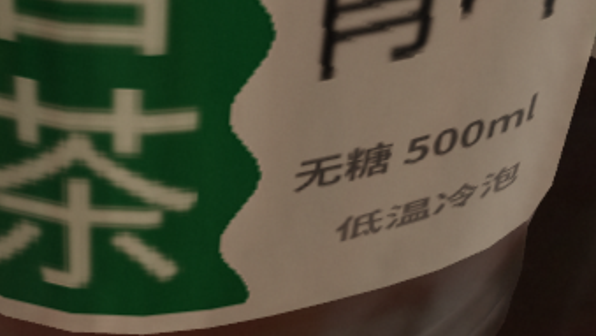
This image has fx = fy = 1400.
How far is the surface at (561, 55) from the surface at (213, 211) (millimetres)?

28

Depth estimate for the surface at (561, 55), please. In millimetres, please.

103

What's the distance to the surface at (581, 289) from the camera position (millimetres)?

150

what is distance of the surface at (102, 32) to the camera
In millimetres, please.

84

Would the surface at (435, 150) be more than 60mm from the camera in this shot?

Yes

